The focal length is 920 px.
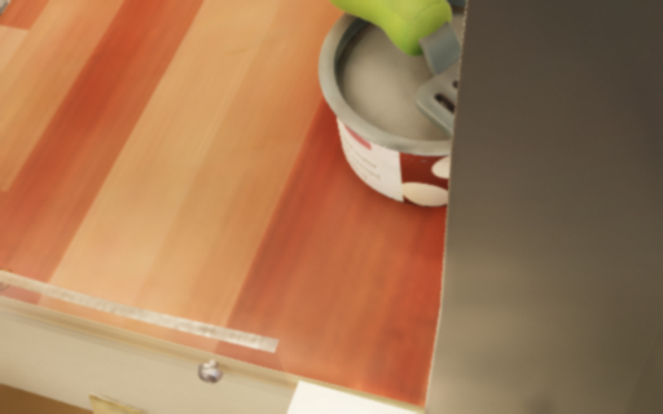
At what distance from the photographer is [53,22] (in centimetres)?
34.3

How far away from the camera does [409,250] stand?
0.893ft

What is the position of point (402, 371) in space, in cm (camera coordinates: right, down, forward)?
(1.9, 4.5, 25.1)

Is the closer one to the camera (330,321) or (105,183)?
(330,321)

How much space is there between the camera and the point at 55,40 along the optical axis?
33.8 cm

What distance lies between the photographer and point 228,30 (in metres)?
0.331

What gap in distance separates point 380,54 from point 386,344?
8.8cm

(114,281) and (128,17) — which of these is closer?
(114,281)

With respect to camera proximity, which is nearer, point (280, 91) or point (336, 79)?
point (336, 79)

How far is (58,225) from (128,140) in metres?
0.038

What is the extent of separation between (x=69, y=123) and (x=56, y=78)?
2.3 cm

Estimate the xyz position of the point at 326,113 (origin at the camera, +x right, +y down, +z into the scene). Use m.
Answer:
(-0.002, -0.031, 0.305)

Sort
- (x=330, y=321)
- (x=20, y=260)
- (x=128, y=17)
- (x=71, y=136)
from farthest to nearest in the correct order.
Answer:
(x=128, y=17), (x=71, y=136), (x=20, y=260), (x=330, y=321)

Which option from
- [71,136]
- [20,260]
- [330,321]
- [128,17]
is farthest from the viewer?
[128,17]

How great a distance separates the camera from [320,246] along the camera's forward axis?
0.276 meters

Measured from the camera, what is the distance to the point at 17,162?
30.8 centimetres

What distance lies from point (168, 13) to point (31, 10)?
54 mm

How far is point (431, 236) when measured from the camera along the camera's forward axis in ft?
0.899

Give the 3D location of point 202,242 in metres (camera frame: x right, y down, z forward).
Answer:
(-0.040, 0.011, 0.282)

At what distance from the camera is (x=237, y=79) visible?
31.7 cm

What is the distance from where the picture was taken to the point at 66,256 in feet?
0.933

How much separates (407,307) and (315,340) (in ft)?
0.091

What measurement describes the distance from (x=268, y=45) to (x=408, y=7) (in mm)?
84
